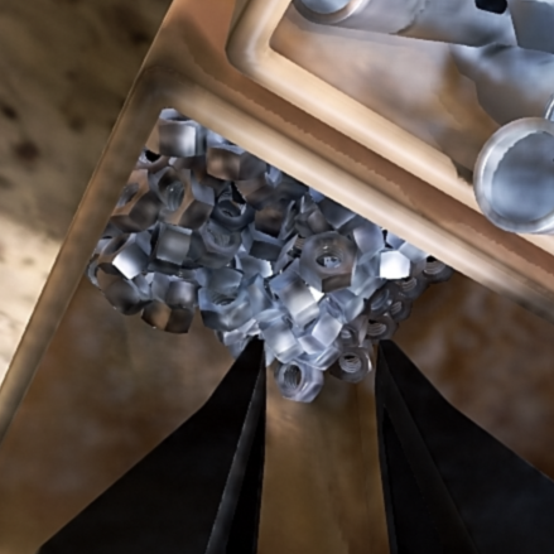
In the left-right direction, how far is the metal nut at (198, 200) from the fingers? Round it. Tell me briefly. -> Just about 3cm left.
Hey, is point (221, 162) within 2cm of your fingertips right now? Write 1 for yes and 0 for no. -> 0
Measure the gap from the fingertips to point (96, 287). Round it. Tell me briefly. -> Something like 9cm.
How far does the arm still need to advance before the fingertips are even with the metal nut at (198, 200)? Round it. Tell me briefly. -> 4cm in the pointing direction.
